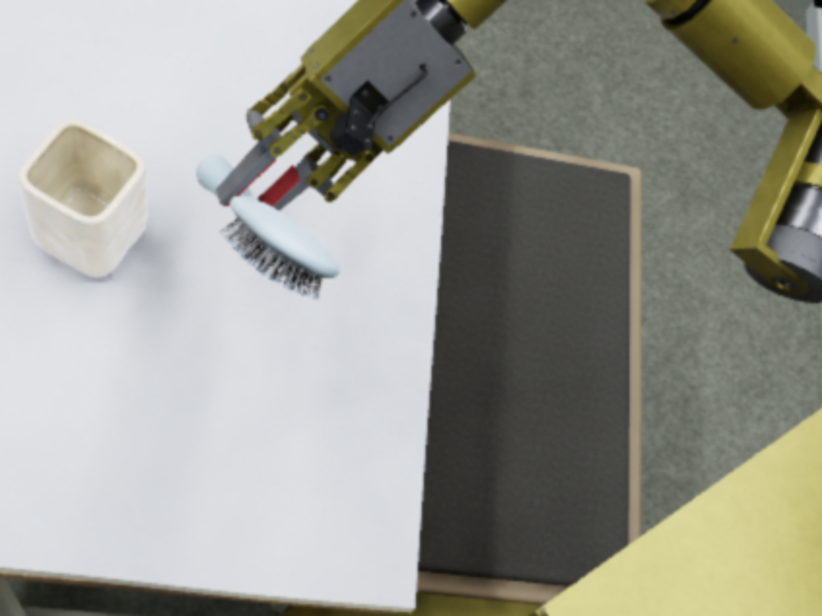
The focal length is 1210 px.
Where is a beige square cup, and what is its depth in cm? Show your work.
Location: (107, 183)
Endpoints: (27, 159), (140, 234)
Span in the image = √((140 − 27)² + (234 − 159)²) = 136 px
True span ≈ 12.0 cm
Depth = focal length × true span / span in the image = 1210 × 12.0 / 136 = 106.8 cm
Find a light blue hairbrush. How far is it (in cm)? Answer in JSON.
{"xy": [286, 241], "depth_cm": 85.2}
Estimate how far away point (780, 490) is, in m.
0.482
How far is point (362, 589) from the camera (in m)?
1.049
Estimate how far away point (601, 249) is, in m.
1.489
